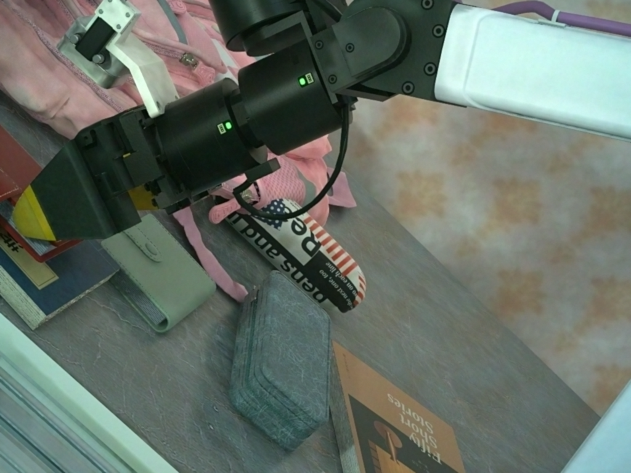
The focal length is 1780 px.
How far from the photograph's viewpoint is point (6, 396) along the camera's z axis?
3.245 feet

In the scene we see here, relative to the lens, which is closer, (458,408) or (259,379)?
(259,379)

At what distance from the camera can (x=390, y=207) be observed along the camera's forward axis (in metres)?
1.750

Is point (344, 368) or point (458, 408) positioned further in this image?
point (458, 408)

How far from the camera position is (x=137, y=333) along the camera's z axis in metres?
1.158

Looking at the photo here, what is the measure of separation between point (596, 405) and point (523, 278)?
0.521 ft

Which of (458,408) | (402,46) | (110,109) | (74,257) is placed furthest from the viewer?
(458,408)

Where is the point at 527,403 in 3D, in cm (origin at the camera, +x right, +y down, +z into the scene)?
(19.8, 15.6, 166.1)

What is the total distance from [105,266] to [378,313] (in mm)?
417

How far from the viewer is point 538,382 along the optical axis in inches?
68.13

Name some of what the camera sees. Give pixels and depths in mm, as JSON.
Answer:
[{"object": "blue grey pencil case", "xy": [267, 332], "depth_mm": 1222}, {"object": "green wallet", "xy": [182, 288], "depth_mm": 1221}]

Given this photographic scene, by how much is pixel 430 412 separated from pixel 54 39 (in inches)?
16.60

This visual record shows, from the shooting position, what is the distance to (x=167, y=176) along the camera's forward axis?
1.048 meters

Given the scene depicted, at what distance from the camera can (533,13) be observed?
5.482ft

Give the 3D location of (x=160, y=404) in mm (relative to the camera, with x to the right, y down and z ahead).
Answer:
(-97, 106, 1114)

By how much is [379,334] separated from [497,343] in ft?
0.838

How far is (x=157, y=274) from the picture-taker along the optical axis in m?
1.206

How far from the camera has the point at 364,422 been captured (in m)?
1.296
